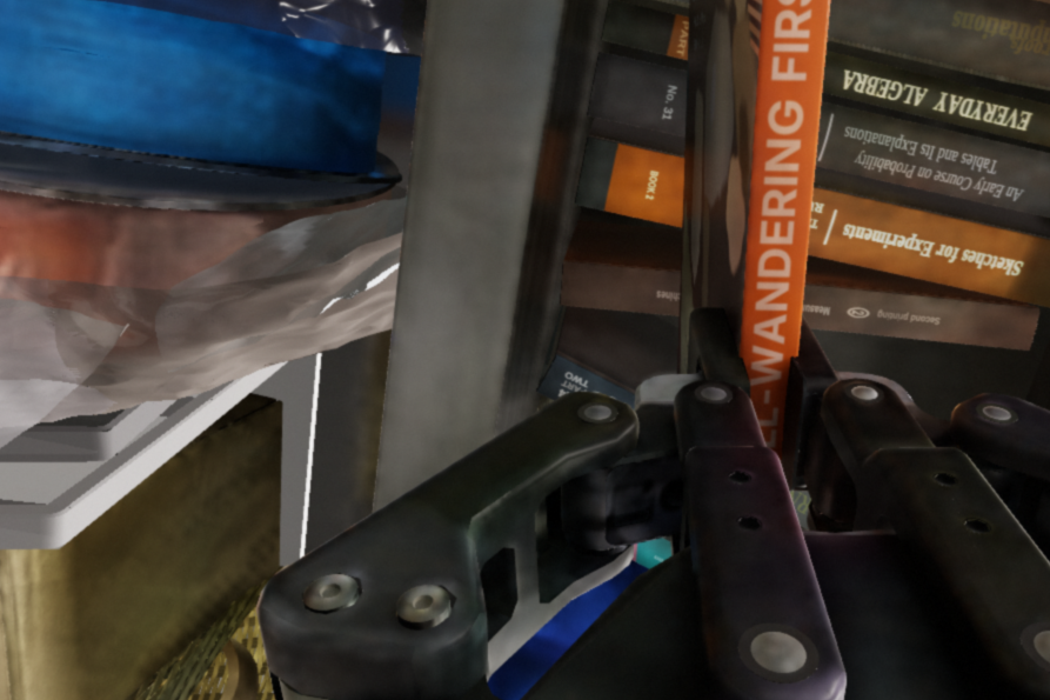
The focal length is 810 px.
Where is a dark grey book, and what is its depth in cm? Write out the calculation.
Pixel: (981, 172)
Edge pixels: (959, 197), (972, 136)
Apparent size = √((972 - 959)² + (197 - 136)²) = 62 px
Physical size ≈ 2.6 cm
Depth = focal length · physical size / apparent size = 810 · 2.6 / 62 = 34.0 cm
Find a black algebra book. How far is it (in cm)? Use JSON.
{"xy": [1043, 125], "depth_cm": 33.6}
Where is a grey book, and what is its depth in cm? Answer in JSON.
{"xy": [971, 18], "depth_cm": 31.7}
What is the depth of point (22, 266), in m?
0.273
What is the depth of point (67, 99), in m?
0.269
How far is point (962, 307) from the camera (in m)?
0.385
